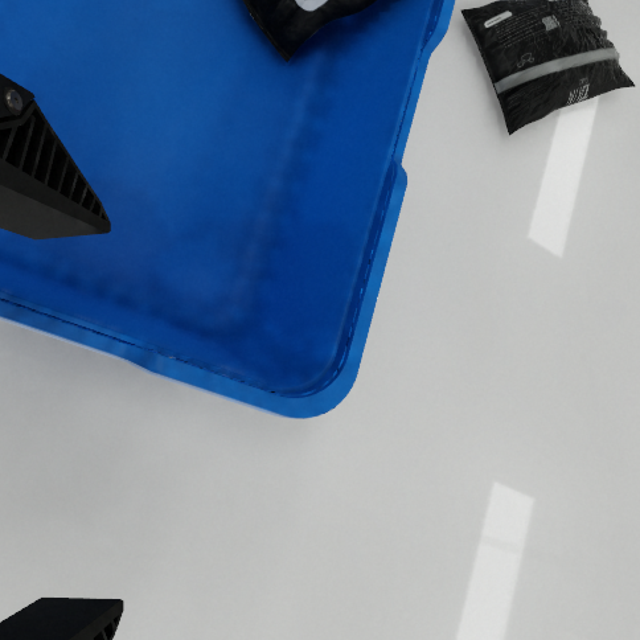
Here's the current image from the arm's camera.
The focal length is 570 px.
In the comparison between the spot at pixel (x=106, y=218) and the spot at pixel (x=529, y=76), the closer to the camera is the spot at pixel (x=106, y=218).
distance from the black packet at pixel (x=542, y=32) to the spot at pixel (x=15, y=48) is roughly three hundred twenty-five millimetres
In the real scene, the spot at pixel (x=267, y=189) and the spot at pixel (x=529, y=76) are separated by two hundred six millimetres, point to point.
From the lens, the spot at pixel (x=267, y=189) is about three hundred nine millimetres away.
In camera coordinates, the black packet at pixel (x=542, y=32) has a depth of three hundred eighty-six millimetres.
